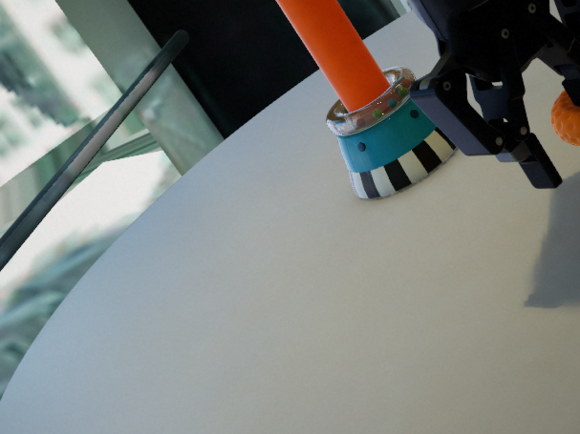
> Please report how much more distance separates the camera from the point at (63,315) than from the toy seen at (388,144).
The gap is 24.7 cm.
> Please report how much more distance separates the camera from the point at (104,307) than from the point at (415,333).
The gap is 39.5 cm.
> Let me know the depth of the point at (341,180).
Somewhere near 110.1 cm.
> Estimate depth: the point at (330,207).
I'd estimate 106.3 cm.
> Looking at this photo, what's the depth of the point at (243,217)?
Looks like 117.1 cm.
> how far is the point at (298,190) from the toy seen at (388,144) in real life
approx 17.2 cm
